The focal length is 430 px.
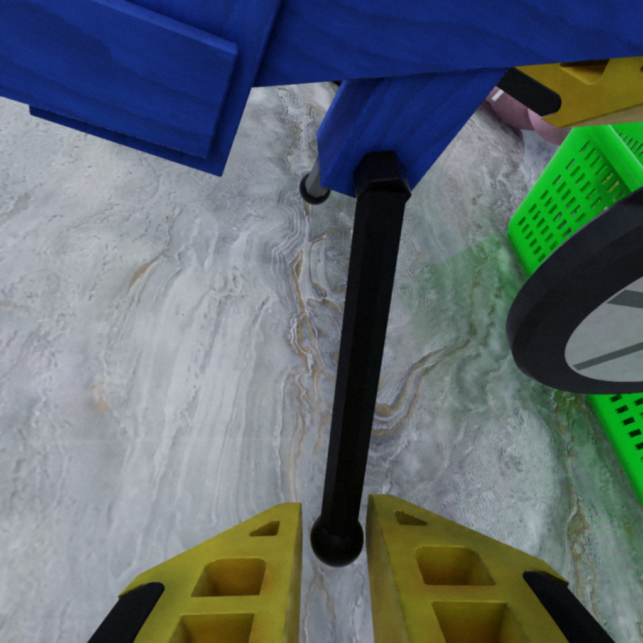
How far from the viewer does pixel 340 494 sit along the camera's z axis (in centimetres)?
8.7

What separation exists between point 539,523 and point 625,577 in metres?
0.057

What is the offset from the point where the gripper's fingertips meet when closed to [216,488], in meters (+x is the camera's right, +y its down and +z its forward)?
(-0.042, 0.020, 0.058)

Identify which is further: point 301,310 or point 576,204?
point 576,204

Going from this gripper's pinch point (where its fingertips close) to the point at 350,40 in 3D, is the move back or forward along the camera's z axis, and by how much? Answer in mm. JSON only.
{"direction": "back", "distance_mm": 45}

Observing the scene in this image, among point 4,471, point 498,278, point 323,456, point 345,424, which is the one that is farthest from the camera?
point 498,278

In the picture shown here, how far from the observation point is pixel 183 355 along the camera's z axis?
0.594ft

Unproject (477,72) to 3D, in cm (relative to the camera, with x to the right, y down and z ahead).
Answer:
(2.2, -3.5, 6.1)

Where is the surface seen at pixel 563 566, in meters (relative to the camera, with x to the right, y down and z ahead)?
(0.119, 0.120, 0.210)

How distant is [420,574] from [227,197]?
0.218 metres

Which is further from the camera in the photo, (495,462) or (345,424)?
(495,462)

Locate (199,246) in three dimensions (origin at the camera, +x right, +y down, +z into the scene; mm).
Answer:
(-61, -38, 215)

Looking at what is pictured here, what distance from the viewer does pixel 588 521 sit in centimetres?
23.3

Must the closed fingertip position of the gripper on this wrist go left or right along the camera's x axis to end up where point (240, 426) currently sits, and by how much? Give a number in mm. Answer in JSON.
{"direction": "left", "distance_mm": 37}

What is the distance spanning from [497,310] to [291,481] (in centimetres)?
19.9

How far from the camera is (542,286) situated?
11.6 cm

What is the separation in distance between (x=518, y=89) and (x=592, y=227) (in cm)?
3.7

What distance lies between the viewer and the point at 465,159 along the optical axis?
412 mm

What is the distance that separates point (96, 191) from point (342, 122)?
176mm

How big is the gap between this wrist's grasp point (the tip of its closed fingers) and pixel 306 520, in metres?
0.076

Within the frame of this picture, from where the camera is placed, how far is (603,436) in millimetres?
279

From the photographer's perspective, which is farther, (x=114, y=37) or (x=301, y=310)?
(x=301, y=310)

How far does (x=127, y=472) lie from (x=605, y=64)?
0.175m

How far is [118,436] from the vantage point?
154 millimetres

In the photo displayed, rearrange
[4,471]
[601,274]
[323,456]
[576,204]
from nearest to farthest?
1. [601,274]
2. [4,471]
3. [323,456]
4. [576,204]

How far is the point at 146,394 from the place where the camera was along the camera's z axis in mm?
166

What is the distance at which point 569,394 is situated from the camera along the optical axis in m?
0.287
